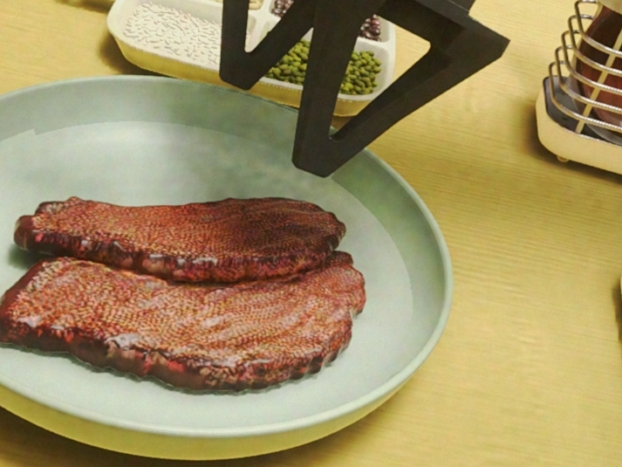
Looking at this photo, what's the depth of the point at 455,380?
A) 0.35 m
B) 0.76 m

A) 0.35 m

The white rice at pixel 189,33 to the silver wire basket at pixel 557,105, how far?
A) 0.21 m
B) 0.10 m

A) 0.21 m

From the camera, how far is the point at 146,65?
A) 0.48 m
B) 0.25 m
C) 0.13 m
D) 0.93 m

A) 0.48 m

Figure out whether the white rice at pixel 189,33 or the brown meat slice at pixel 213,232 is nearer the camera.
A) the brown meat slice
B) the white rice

A) the brown meat slice

